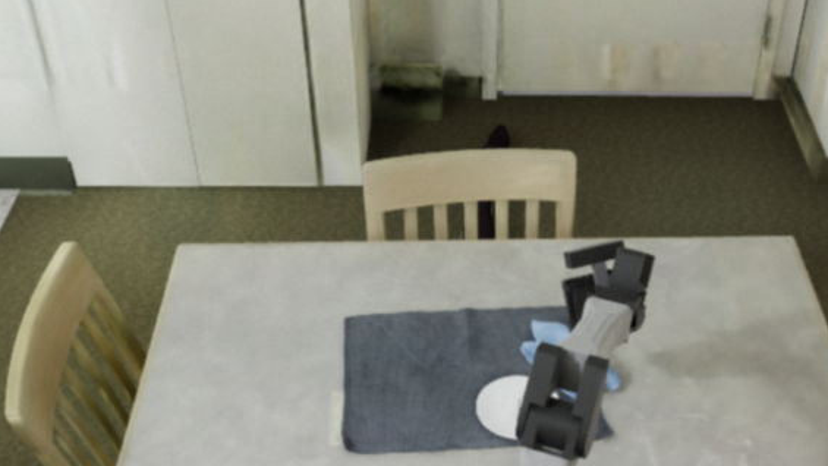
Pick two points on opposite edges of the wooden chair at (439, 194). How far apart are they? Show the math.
Physical size ≈ 41.4 cm
Edges: (365, 196), (575, 193)
Apparent size = √((575 - 365)² + (196 - 193)²) = 210 px
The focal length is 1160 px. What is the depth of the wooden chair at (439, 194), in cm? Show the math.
Distance from the camera = focal length · physical size / apparent size = 1160 · 41.4 / 210 = 228.7 cm
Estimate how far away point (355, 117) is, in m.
3.489
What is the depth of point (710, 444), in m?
1.875
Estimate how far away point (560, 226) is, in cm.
234.4
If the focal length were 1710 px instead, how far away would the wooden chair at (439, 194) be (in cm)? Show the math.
Distance from the camera = focal length · physical size / apparent size = 1710 · 41.4 / 210 = 337.1 cm
